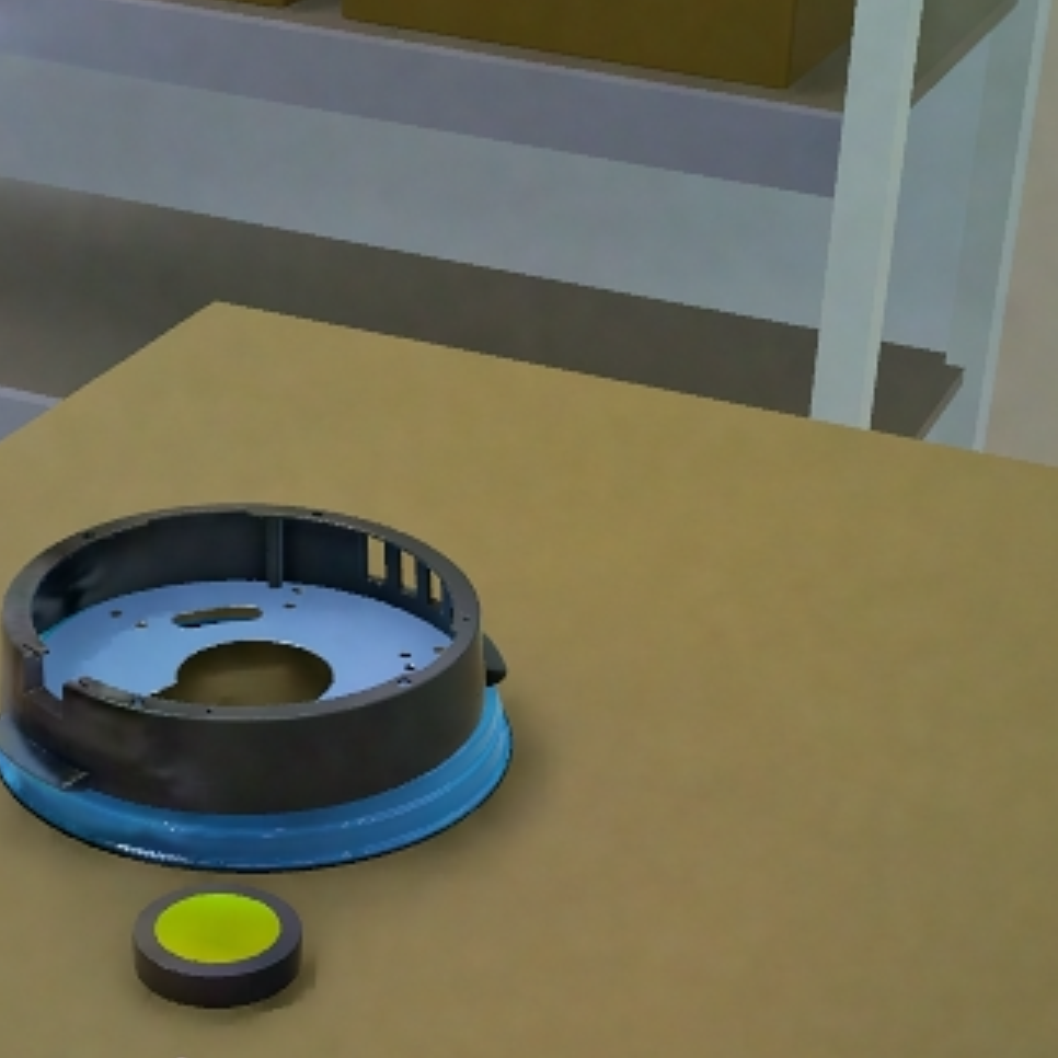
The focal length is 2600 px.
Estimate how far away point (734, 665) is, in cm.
130.6
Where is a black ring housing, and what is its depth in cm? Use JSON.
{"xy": [330, 550], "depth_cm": 126.7}
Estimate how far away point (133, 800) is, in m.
1.099
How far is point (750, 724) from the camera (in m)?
1.254
